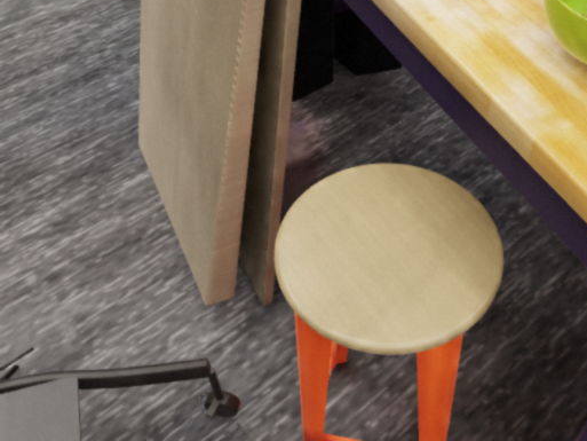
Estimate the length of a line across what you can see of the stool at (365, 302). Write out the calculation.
Real span ≈ 28.2 cm
Opposite edges: (287, 302), (491, 302)
Span in the image = 491 - 287 = 204 px
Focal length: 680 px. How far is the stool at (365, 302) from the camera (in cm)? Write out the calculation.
Depth = focal length * real span / span in the image = 680 * 28.2 / 204 = 94.0 cm
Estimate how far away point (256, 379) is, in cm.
156.4
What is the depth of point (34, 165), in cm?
202.3
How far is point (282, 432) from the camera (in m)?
1.48
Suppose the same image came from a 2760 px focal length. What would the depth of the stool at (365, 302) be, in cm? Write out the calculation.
Depth = focal length * real span / span in the image = 2760 * 28.2 / 204 = 381.5 cm
